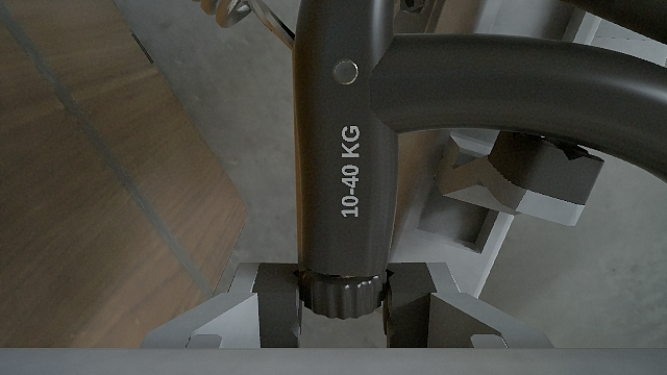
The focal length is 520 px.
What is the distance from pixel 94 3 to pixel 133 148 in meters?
0.193

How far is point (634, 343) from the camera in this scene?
0.784 meters

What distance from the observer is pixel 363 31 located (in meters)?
0.090

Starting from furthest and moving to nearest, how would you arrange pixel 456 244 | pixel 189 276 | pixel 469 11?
pixel 189 276, pixel 456 244, pixel 469 11

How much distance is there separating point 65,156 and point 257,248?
14.40 inches

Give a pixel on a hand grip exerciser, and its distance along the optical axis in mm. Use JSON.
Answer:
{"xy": [336, 142], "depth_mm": 97}

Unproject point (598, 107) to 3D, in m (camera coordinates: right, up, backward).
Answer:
(0.048, 0.014, -0.093)

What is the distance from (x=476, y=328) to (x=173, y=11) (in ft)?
2.058

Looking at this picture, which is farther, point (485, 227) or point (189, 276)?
point (189, 276)

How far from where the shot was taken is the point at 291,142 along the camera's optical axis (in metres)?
0.685

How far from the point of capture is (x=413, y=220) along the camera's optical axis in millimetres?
156

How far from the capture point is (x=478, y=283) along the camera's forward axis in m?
0.163

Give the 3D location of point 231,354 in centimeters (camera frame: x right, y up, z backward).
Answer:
(-1.5, -2.4, -7.5)

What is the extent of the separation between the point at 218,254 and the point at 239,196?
152mm

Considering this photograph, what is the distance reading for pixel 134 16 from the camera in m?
0.634

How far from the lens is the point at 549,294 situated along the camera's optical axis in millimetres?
757

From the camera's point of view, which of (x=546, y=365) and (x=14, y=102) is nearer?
(x=546, y=365)

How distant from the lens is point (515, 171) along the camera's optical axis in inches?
4.13
